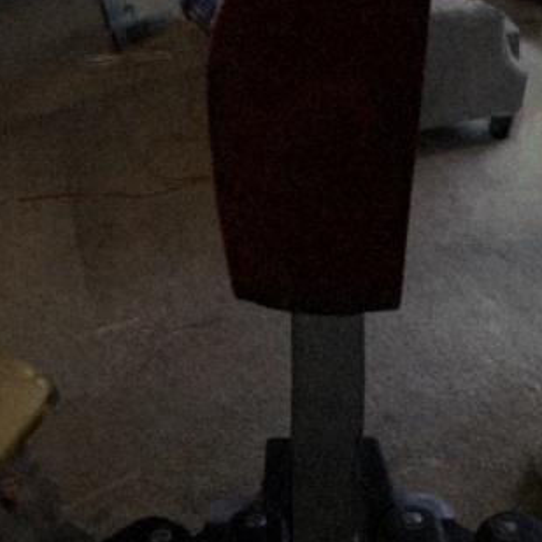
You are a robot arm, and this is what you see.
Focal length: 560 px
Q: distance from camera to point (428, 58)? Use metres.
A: about 1.715 m
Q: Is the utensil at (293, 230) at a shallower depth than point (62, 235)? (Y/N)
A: Y
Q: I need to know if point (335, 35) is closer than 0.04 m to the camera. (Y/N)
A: N
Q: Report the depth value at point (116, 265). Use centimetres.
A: about 169.5 cm
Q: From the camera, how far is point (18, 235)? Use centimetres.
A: about 183.4 cm
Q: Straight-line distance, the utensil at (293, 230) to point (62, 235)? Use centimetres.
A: about 185.8 cm
